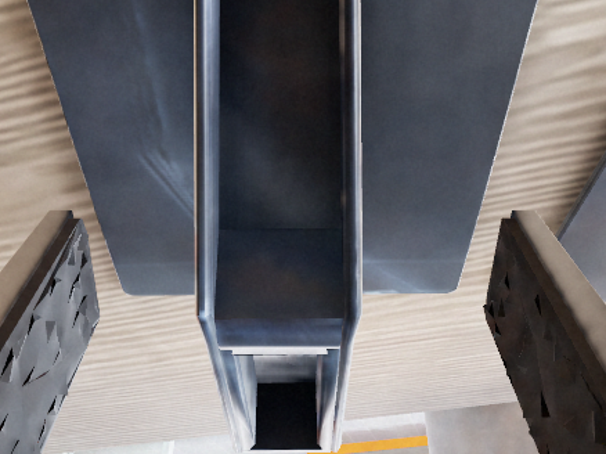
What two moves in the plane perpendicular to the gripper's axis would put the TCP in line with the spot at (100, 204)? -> left 57 millimetres, down 25 millimetres
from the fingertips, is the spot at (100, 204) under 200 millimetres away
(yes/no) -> yes
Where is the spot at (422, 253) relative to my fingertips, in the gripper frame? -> right 41 millimetres, down 51 millimetres, forward 75 millimetres
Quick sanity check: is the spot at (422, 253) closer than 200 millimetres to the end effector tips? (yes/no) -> yes
